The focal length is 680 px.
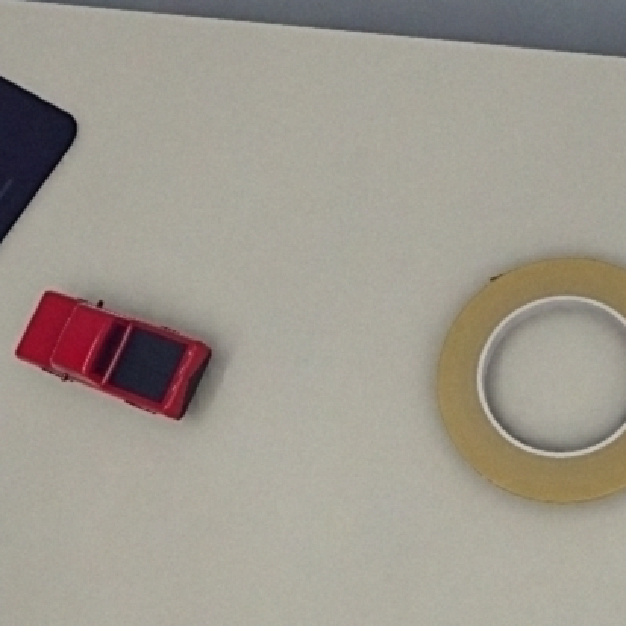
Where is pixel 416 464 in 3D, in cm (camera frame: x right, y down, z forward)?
(5.1, 7.4, 31.7)

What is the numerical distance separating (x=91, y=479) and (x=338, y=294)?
0.166 meters

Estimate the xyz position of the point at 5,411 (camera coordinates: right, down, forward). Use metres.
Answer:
(-0.169, 0.062, 0.426)

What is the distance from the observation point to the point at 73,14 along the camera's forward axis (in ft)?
1.750

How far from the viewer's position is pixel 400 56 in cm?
41.5

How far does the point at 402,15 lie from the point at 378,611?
46.2 cm

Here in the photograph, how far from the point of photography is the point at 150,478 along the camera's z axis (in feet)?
1.219

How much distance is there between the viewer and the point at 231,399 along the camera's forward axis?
0.371m

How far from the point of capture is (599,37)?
0.512 m

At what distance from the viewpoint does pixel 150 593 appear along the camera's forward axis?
13.60 inches

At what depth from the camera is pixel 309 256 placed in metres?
0.387

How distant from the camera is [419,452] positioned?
0.319 meters
